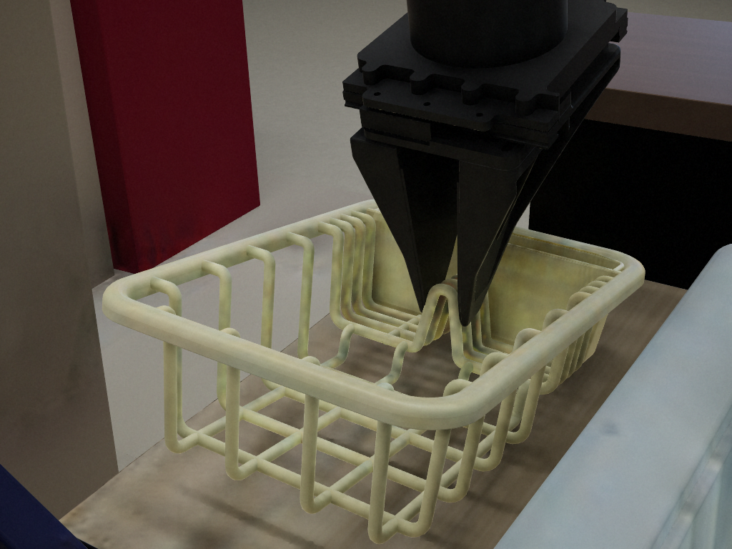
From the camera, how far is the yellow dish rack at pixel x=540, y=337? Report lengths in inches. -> 12.0
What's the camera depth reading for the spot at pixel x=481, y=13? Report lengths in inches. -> 12.6
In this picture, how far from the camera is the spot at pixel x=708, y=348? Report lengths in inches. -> 10.6
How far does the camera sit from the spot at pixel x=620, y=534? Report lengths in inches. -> 8.1
